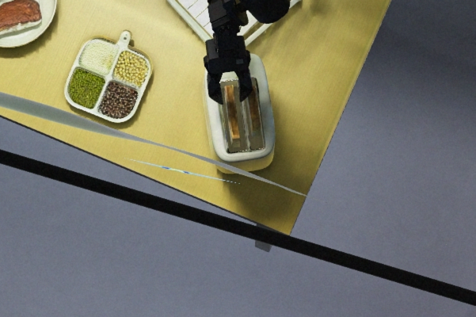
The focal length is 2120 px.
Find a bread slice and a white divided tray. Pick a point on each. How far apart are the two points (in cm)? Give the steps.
Bread slice: at (231, 119), depth ≈ 441.3 cm
White divided tray: at (127, 39), depth ≈ 462.2 cm
Gap in the image plane ≈ 28.6 cm
Depth gap = 462.2 - 441.3 = 20.9 cm
Total distance = √(gap in the image plane² + depth gap²) = √(28.6² + 20.9²) = 35.4 cm
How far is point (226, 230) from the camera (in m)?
3.360
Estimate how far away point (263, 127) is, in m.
4.435
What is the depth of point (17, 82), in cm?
463.5
